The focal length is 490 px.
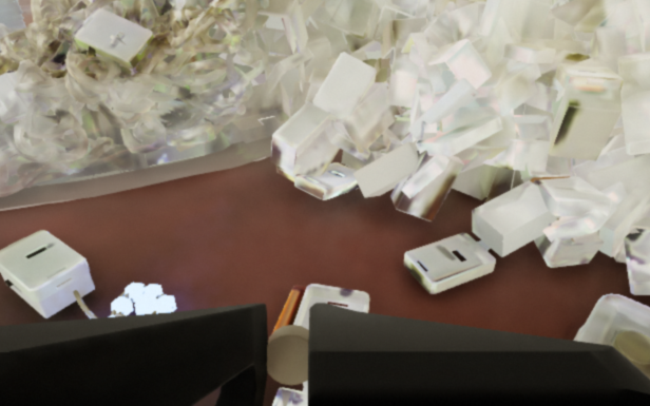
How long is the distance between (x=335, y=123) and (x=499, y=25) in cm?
7.6

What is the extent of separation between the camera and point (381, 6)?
0.230 metres

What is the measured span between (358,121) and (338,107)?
0.42 inches

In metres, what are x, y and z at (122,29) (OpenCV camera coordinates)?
(-0.085, -0.074, 0.211)

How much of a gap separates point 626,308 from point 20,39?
10.68 inches

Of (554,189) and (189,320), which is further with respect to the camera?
(554,189)

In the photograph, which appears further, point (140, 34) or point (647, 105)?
point (140, 34)

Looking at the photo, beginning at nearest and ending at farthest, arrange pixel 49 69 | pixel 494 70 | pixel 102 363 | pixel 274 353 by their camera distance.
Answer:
pixel 102 363 < pixel 274 353 < pixel 494 70 < pixel 49 69

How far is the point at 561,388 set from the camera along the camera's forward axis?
2.3cm

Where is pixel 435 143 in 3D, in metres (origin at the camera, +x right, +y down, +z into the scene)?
(0.041, -0.022, 0.180)

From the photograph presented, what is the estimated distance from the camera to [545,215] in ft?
0.569

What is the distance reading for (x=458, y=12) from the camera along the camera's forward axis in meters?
0.205

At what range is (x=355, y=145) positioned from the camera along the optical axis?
21.4 centimetres

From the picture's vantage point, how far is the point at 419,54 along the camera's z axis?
19.8cm

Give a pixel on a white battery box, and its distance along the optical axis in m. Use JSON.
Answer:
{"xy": [44, 285], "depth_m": 0.154}

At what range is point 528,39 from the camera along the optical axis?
20.9cm

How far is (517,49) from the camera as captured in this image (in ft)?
0.634

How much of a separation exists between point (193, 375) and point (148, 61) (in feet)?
0.608
